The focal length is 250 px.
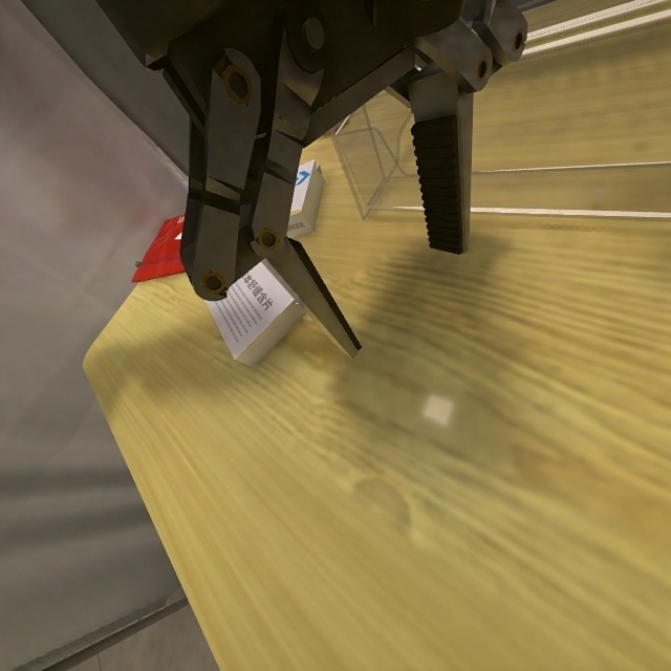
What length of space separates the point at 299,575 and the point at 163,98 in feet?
2.010

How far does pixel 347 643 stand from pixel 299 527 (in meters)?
0.051

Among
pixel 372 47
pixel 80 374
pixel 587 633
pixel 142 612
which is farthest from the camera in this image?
pixel 142 612

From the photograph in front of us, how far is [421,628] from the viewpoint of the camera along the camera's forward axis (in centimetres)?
10.7

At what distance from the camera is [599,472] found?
0.104 meters

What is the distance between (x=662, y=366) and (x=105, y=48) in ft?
2.084

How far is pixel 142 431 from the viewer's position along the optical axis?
0.240 meters

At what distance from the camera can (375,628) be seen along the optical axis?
0.371 feet

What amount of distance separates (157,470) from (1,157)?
44.7 centimetres

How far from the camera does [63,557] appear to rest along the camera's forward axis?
0.551 meters

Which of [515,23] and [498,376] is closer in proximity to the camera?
[515,23]

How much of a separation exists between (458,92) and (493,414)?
139 mm

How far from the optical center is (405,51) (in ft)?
0.236

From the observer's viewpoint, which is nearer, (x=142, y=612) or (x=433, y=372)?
(x=433, y=372)

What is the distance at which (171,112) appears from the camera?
0.395 m

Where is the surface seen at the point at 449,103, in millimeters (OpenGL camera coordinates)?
(42, 86, -91)

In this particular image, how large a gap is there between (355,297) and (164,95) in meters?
0.483

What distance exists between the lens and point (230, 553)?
15.5cm

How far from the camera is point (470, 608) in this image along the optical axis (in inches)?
4.07

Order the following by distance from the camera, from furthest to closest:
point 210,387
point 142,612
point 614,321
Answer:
point 142,612, point 210,387, point 614,321

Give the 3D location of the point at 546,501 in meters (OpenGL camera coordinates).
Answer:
(0.092, -0.072, -0.107)

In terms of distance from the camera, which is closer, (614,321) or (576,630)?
(576,630)

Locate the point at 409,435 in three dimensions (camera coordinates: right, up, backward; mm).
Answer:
(42, -57, -140)
